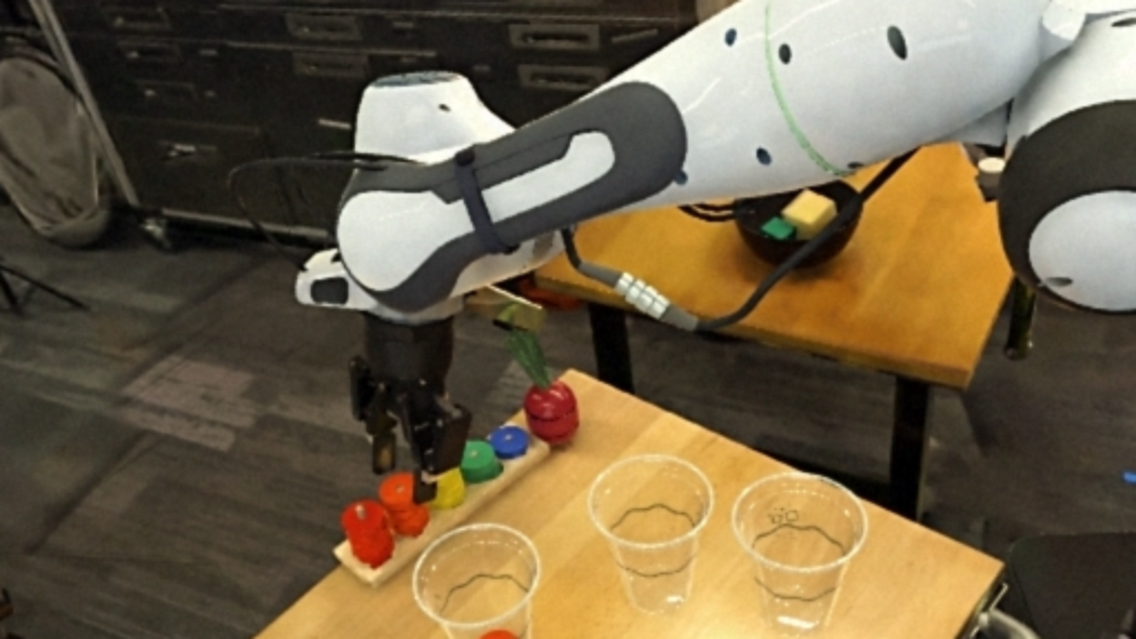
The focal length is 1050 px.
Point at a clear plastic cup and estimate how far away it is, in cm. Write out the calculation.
Position in the image: (651, 511)
Edges: (626, 594), (662, 455)
Span in pixels = sqrt((662 - 626)^2 + (594 - 455)^2) = 144 px
Actual span ≈ 11.5 cm
Distance = focal length * actual span / span in pixels = 1050 * 11.5 / 144 = 83.9 cm
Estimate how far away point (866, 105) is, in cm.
50.5
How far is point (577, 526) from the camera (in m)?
0.924
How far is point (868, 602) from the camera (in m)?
0.820
